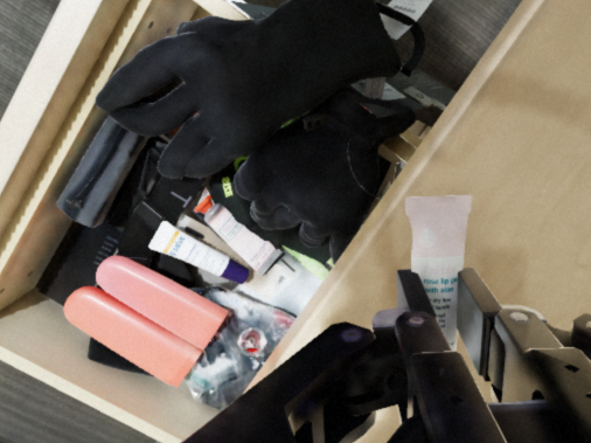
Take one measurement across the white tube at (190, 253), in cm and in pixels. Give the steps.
Real span ≈ 6.3 cm
Endpoints: (155, 233), (224, 272)
Span in the image = √((224 - 155)² + (272 - 233)²) = 79 px
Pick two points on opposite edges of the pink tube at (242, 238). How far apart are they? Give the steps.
Real span ≈ 7.3 cm
Endpoints: (210, 208), (271, 265)
Span in the image = √((271 - 210)² + (265 - 208)²) = 83 px
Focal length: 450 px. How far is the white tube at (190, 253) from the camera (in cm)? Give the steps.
Distance = focal length · real span / span in the image = 450 · 6.3 / 79 = 35.9 cm
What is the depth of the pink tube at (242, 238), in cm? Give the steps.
Distance = focal length · real span / span in the image = 450 · 7.3 / 83 = 39.6 cm
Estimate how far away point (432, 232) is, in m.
0.158
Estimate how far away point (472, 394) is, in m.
0.086
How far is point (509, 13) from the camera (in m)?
0.883
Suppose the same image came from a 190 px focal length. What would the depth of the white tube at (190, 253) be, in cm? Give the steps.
Distance = focal length · real span / span in the image = 190 · 6.3 / 79 = 15.2 cm
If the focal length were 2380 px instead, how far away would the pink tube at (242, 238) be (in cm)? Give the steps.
Distance = focal length · real span / span in the image = 2380 · 7.3 / 83 = 209.3 cm
